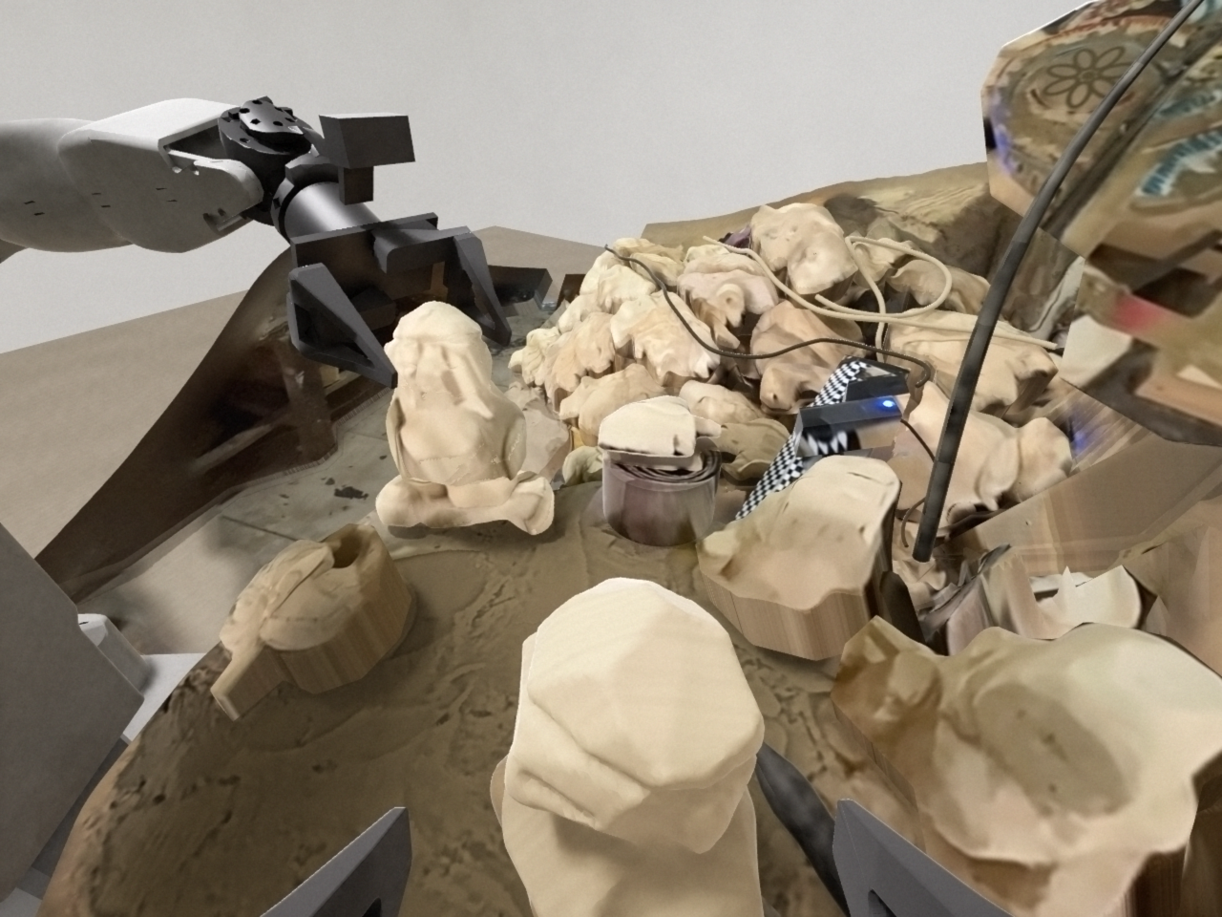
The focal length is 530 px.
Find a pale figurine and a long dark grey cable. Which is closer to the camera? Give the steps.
Pale figurine: pixel (662, 757), depth: about 12.2 cm
Long dark grey cable: pixel (1029, 221), depth: about 23.1 cm
Compare the depths: 12.2 < 23.1
Closer: pale figurine
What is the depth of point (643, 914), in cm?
15.3
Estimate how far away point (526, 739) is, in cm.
13.8
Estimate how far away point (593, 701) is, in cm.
12.7
